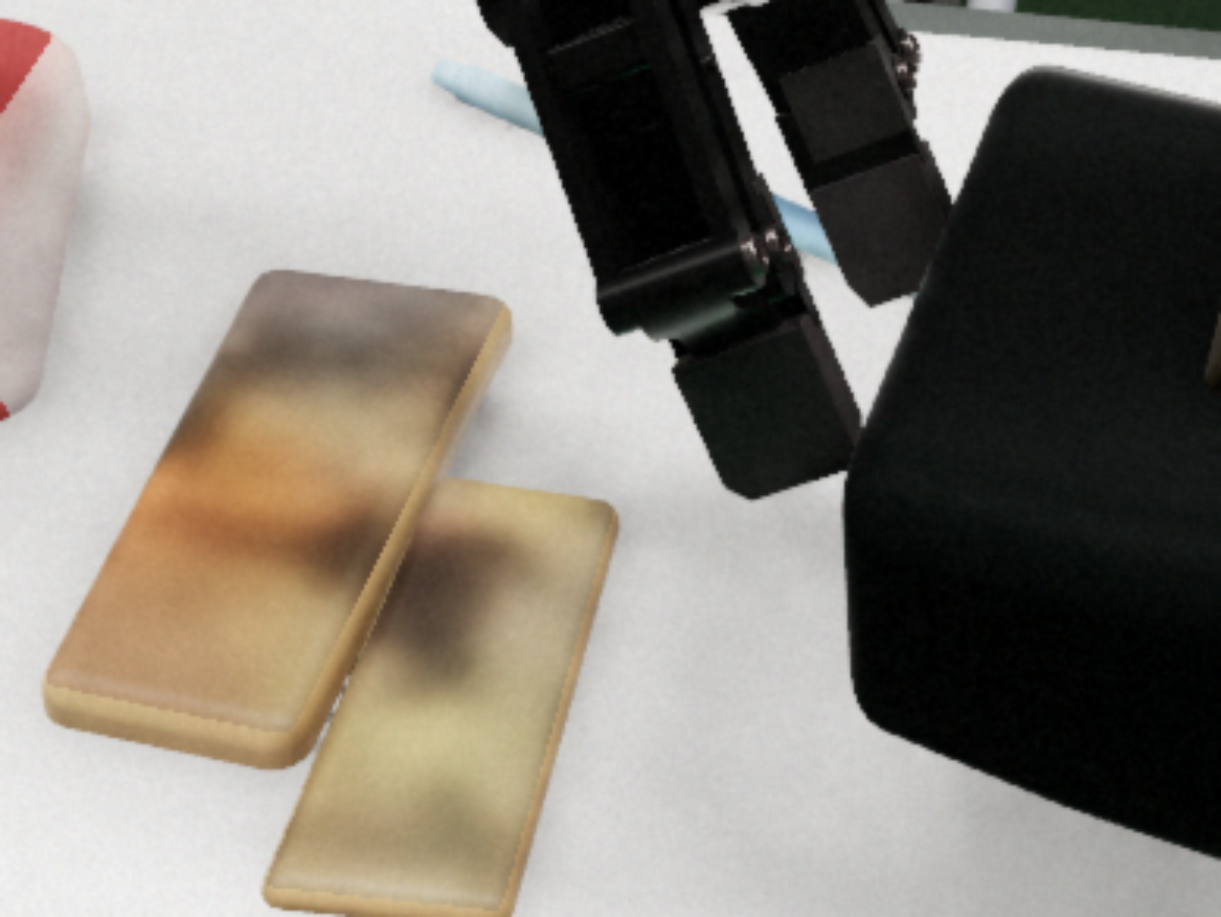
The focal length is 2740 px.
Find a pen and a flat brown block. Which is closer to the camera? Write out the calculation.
Pen: pixel (494, 102), depth ≈ 54.8 cm
Flat brown block: pixel (321, 513), depth ≈ 44.5 cm
Depths: 44.5 < 54.8
Closer to the camera: flat brown block
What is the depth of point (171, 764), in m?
0.41
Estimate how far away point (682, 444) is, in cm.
47.3
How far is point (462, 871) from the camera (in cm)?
39.1
